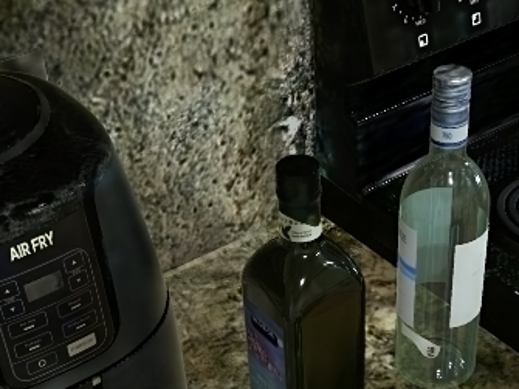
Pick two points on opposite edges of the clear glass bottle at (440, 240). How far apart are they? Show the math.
True span: about 7.3 cm
Edges: (398, 240), (486, 242)
Span in the image = sqrt((486 - 398)^2 + (242 - 240)^2) = 88 px
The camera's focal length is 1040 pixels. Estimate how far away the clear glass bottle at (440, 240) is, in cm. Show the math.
Depth = focal length * true span / span in the image = 1040 * 7.3 / 88 = 86.3 cm
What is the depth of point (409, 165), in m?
1.154
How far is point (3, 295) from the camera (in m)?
0.697
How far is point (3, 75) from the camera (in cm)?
80.6
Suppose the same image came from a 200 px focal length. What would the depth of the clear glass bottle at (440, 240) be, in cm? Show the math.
Depth = focal length * true span / span in the image = 200 * 7.3 / 88 = 16.6 cm
